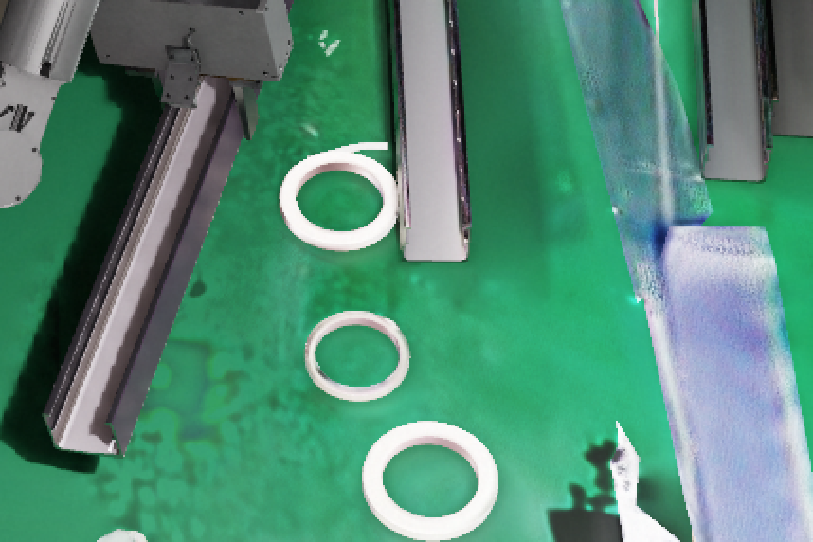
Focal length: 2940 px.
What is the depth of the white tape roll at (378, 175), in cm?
261.6
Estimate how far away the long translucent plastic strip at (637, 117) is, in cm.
275.4
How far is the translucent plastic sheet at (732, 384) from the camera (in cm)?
253.9
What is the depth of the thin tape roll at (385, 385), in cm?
243.1
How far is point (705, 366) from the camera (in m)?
2.447
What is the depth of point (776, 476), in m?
2.380
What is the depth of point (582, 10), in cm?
269.7
